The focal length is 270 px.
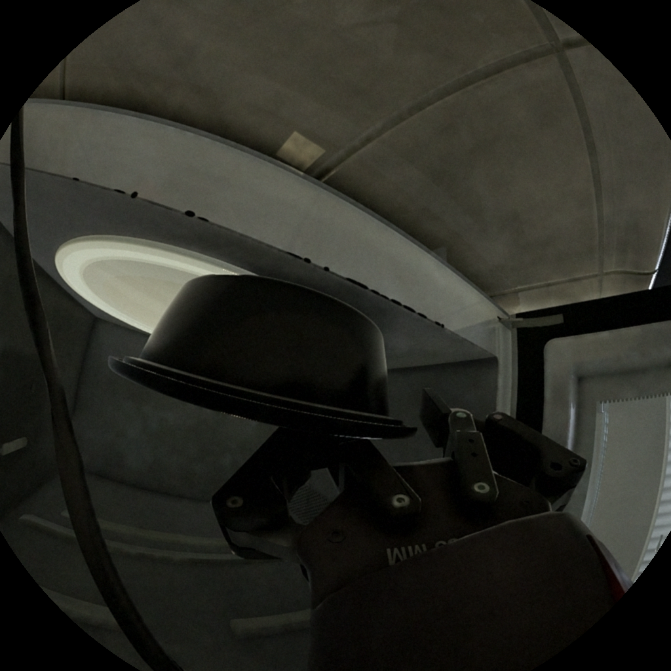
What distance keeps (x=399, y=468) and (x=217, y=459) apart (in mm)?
360

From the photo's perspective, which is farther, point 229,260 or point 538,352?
point 538,352

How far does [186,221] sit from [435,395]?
150 mm

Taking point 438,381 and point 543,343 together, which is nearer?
point 543,343

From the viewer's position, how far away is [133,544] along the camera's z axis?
0.491 ft

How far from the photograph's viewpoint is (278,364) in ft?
0.295

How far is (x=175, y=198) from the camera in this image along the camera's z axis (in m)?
0.069

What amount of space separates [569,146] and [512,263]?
3.61 inches

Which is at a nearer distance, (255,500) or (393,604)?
(393,604)

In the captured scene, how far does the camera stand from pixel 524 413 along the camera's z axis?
14.0 centimetres

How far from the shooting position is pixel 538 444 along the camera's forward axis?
0.083 metres

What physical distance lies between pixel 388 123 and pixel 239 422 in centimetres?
40.7

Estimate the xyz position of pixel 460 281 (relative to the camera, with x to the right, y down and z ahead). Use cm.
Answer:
(7.5, -3.2, 14.6)

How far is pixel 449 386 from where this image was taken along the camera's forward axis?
0.620ft

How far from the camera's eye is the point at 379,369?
12.3cm

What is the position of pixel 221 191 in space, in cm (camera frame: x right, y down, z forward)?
(-4.0, -5.0, 7.8)

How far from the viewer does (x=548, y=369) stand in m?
0.134
